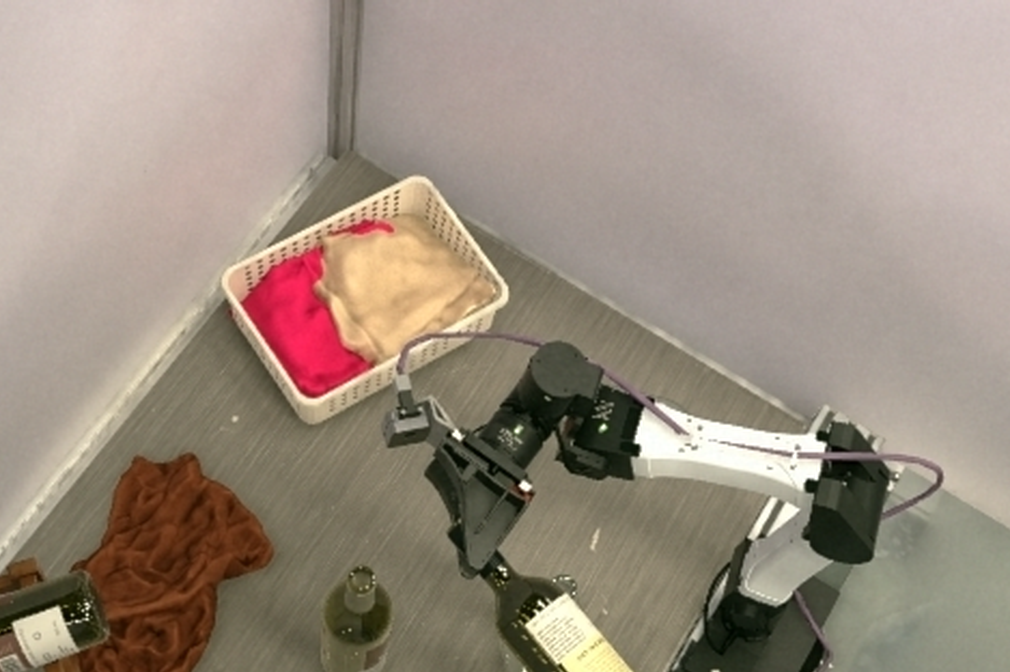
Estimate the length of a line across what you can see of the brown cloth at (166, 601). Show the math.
True size ~ 16.3 cm
Opposite edges: (94, 551), (210, 632)
Size in pixels = sqrt((210 - 94)**2 + (632 - 551)**2) = 141 px
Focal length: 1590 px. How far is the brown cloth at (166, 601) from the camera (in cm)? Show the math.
Depth = focal length * true size / size in pixels = 1590 * 16.3 / 141 = 183.8 cm
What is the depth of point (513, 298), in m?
2.043
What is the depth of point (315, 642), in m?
1.827
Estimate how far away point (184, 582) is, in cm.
178.9
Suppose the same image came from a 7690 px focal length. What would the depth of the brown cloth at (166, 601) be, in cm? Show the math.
Depth = focal length * true size / size in pixels = 7690 * 16.3 / 141 = 889.0 cm
